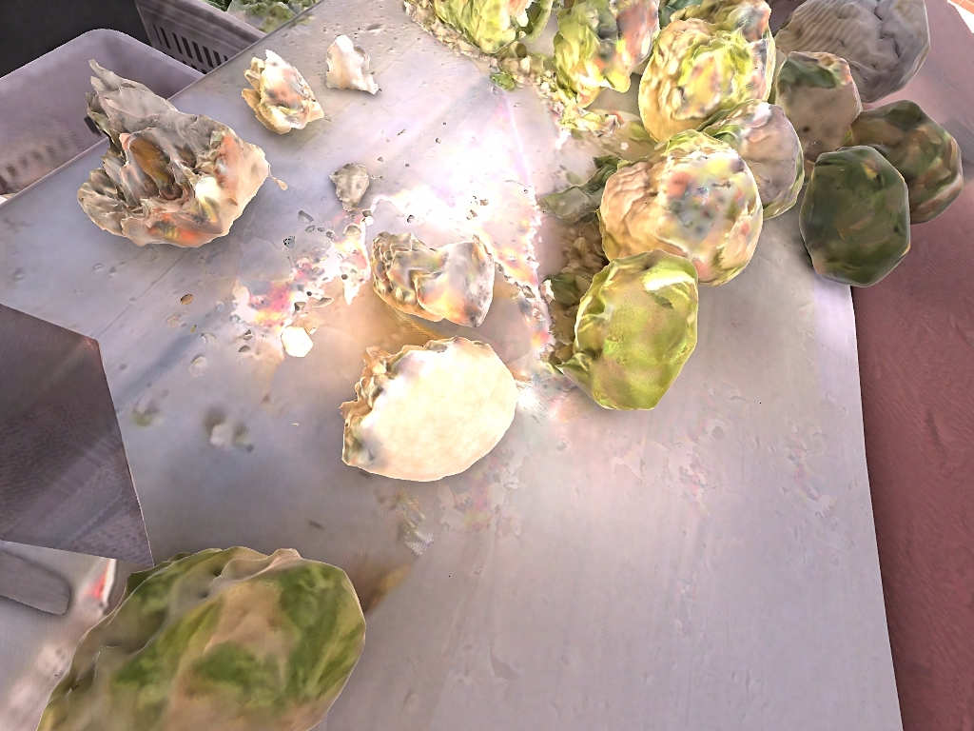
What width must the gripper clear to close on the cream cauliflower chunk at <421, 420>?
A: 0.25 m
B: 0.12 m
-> B
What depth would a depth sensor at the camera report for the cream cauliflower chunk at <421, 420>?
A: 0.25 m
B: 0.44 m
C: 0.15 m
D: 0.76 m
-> A
